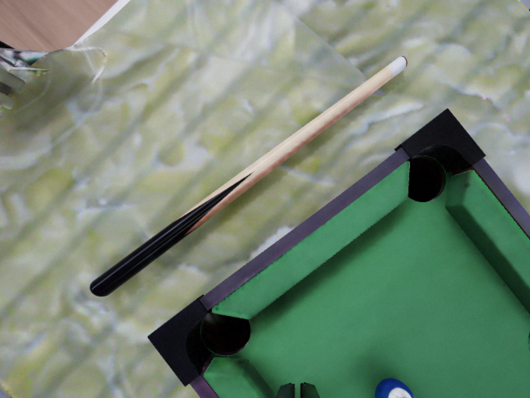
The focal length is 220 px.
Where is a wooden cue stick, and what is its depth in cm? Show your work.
Position in the image: (345, 104)
Endpoints: (92, 294), (406, 58)
Span in the image = √((406 − 92)² + (294 − 58)²) = 393 px
Actual span ≈ 34.7 cm
Distance from the camera = focal length × actual span ÷ span in the image = 220 × 34.7 ÷ 393 = 19.4 cm
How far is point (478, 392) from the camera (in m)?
0.151
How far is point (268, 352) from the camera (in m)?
0.151
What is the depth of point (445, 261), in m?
0.153
